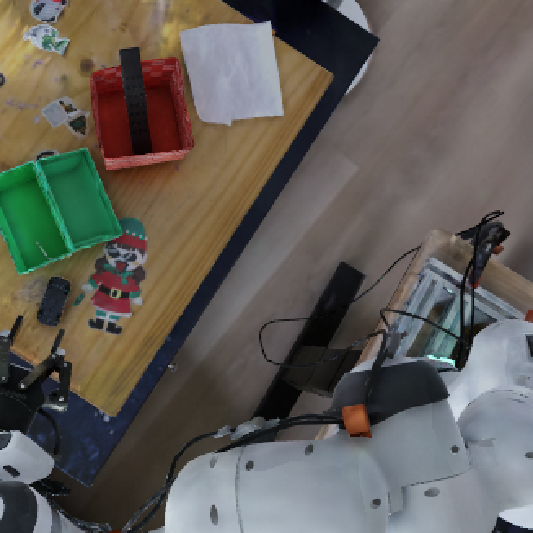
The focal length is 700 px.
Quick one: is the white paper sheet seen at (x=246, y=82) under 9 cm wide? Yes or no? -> no
